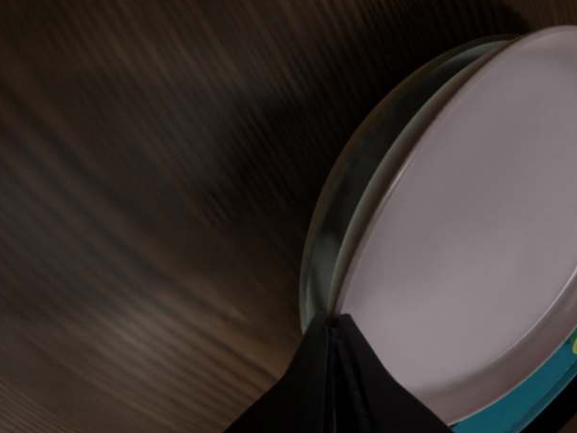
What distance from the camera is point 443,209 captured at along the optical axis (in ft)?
0.33

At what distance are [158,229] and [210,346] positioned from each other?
0.06 m

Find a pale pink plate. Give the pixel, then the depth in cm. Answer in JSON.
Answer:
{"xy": [454, 234], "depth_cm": 10.8}

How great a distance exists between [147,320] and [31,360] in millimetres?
64

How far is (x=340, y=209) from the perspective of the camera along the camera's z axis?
0.12 meters

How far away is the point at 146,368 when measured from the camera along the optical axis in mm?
135

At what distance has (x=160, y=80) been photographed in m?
0.09

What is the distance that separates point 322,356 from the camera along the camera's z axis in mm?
67

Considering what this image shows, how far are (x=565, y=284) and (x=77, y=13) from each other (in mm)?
256

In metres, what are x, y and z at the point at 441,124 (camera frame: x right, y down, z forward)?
(0.043, -0.026, 0.088)

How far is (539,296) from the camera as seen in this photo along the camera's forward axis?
149 mm

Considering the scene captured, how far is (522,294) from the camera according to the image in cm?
14.1

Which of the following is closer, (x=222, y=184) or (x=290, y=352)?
(x=222, y=184)

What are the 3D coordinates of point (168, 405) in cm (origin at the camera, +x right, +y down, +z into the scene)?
(-6.1, 9.3, 14.8)

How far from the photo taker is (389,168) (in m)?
0.07

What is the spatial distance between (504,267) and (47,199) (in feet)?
0.57

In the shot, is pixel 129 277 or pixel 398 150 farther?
pixel 129 277

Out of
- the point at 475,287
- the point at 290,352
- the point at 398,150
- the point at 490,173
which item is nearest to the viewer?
the point at 398,150
